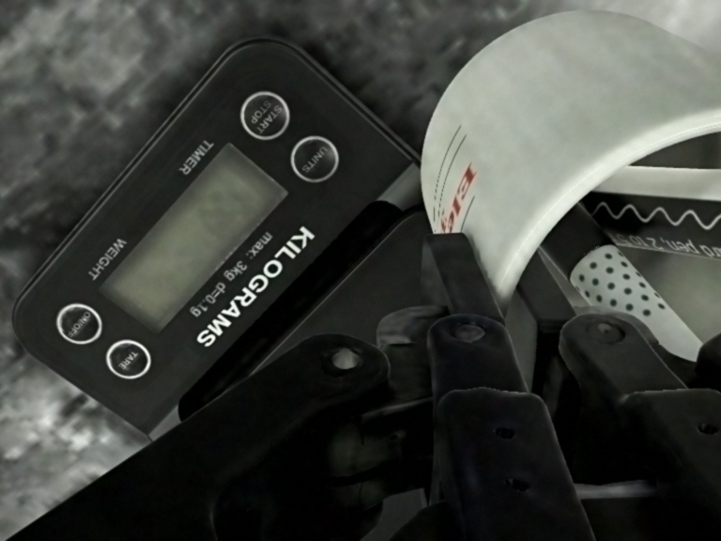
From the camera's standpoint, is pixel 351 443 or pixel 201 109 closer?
pixel 351 443

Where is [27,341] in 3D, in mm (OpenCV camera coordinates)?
(-106, 23, 282)

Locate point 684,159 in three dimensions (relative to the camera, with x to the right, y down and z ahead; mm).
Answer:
(84, -29, 233)

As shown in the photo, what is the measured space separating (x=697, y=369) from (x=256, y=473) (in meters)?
0.064

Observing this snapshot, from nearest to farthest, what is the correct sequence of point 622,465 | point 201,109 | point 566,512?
point 566,512
point 622,465
point 201,109

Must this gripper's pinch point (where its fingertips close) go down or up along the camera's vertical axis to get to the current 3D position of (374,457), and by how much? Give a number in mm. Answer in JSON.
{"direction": "down", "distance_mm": 24}

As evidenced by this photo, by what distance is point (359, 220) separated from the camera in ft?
0.910

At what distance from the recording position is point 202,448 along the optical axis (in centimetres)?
10.2

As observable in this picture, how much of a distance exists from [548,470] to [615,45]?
0.116 meters

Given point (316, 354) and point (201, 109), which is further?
point (201, 109)

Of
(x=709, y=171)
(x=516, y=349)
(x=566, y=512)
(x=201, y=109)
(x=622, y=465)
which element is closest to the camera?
(x=566, y=512)

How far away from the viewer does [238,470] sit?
0.100 metres

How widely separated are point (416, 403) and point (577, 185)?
4.4 cm

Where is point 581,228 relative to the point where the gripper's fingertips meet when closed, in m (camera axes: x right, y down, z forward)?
(0.026, -0.011, 0.019)

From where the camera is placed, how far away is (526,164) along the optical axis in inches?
6.17

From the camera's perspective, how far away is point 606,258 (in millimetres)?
188

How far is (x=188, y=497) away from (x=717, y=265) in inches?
6.66

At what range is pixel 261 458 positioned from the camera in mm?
103

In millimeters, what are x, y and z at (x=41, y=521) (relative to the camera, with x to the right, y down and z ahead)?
(-32, 25, 90)

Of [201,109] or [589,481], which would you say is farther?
[201,109]

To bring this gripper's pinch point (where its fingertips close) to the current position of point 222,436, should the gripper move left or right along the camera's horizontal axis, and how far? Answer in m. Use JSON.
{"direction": "left", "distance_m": 0.038}

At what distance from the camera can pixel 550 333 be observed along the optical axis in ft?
0.452

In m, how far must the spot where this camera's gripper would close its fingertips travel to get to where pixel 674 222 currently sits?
0.041

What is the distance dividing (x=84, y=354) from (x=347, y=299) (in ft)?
0.291

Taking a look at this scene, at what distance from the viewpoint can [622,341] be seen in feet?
0.418

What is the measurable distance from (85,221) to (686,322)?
17.2cm

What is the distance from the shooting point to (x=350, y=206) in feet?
0.890
